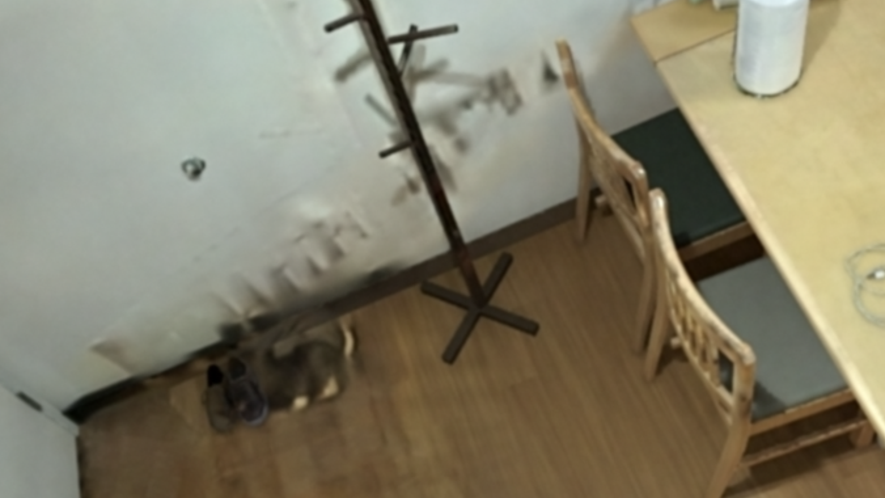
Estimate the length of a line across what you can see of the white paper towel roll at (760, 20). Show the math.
Physical size ≈ 14.2 cm
Endpoints: (737, 18), (804, 26)
Apparent size = sqrt((804 - 737)^2 + (26 - 18)^2) = 67 px
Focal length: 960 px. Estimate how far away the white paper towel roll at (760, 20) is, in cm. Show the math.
Depth = focal length * physical size / apparent size = 960 * 14.2 / 67 = 203.5 cm
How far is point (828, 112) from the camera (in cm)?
219.2
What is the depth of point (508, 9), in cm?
237.5
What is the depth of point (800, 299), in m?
2.01
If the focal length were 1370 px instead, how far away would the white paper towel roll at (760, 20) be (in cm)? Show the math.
Depth = focal length * physical size / apparent size = 1370 * 14.2 / 67 = 290.4 cm
